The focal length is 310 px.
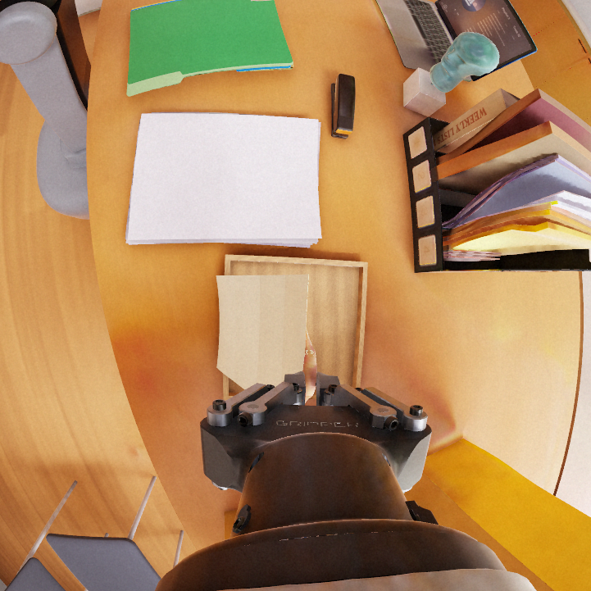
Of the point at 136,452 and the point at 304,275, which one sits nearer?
the point at 304,275

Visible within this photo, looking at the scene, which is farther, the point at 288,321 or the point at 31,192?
the point at 31,192

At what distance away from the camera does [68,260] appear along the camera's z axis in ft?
3.53

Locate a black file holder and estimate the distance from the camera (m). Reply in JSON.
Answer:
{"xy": [427, 195], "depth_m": 0.479}

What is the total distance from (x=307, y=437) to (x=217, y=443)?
0.04 meters

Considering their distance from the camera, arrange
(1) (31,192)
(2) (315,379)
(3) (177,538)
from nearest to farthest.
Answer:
(2) (315,379), (1) (31,192), (3) (177,538)

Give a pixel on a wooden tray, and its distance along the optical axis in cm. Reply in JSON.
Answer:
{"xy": [261, 259], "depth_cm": 46.4}

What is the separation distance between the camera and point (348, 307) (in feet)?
1.68

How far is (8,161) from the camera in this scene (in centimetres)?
95.9

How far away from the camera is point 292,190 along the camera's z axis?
478 mm

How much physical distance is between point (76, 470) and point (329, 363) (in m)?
1.52

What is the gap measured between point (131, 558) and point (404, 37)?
1.80 metres

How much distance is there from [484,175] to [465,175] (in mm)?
31

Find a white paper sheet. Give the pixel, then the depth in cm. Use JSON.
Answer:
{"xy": [252, 182], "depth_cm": 46.6}

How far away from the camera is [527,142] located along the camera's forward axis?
243 mm

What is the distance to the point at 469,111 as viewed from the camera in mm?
386

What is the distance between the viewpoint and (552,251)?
0.44 metres

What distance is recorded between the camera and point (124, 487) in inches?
45.55

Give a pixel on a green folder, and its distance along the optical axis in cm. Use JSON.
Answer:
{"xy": [177, 30], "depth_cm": 40.7}

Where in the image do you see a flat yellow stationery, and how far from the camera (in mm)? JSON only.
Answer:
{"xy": [556, 235], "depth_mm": 293}

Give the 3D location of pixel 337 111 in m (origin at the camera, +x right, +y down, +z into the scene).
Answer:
(0.072, -0.315, 0.461)

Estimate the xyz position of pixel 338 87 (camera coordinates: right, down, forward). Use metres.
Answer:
(0.076, -0.363, 0.448)
